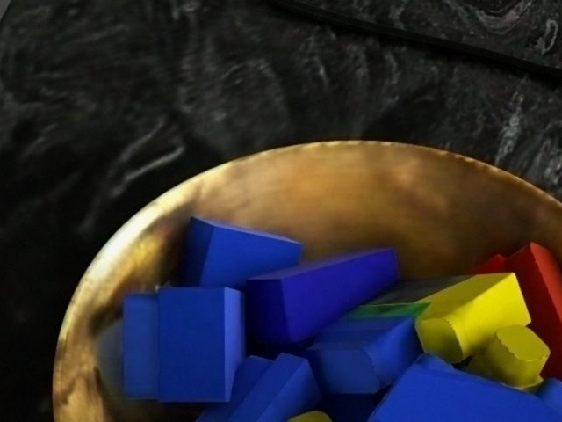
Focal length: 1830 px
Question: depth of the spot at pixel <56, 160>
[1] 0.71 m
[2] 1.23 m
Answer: [2]

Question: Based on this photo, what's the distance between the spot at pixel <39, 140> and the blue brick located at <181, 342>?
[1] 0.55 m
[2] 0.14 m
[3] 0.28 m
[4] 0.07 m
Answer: [3]

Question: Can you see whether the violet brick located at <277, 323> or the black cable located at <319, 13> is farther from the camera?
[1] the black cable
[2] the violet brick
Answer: [1]

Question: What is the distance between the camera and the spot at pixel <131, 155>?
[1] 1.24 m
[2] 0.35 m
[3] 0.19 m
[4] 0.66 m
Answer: [1]

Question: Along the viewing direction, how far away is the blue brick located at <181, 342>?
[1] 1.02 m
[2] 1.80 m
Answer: [1]

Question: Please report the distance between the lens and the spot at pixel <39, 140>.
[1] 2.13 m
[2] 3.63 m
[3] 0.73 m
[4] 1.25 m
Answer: [4]

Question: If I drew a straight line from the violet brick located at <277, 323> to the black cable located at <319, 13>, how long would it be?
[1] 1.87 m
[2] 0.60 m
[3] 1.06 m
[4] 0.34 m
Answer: [4]

